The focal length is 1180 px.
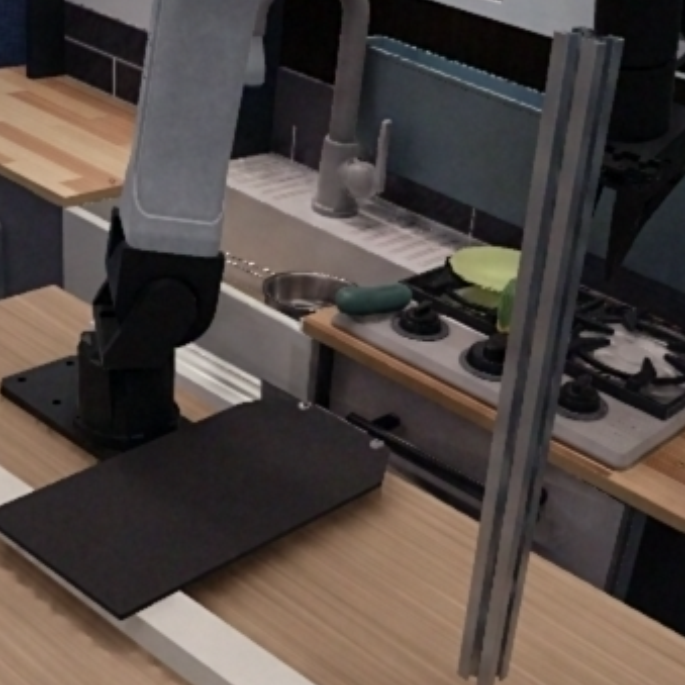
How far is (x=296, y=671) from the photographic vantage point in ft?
1.982

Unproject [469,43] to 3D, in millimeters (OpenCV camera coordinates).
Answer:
(142, -331, 1318)

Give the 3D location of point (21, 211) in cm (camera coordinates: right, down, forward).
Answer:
(-32.8, -13.4, 126.4)

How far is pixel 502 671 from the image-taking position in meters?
0.605

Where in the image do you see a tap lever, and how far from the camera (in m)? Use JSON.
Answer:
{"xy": [358, 186], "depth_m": 1.190}

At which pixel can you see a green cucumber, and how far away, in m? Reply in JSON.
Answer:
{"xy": [401, 300], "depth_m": 0.994}

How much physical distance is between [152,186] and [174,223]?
0.025 metres

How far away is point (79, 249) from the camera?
47.32 inches

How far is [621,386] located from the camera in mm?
905

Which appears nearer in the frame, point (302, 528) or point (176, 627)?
point (176, 627)

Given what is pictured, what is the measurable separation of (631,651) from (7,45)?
1.221 meters

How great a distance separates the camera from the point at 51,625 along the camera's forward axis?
65.0 cm

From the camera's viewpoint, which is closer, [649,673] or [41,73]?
[649,673]

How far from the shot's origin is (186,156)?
71.9 cm

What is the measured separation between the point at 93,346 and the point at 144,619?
21.6 centimetres

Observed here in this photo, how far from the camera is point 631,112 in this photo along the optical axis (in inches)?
30.95

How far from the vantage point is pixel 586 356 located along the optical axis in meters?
0.937

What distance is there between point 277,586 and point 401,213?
63.1cm

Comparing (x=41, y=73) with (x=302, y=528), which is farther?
(x=41, y=73)
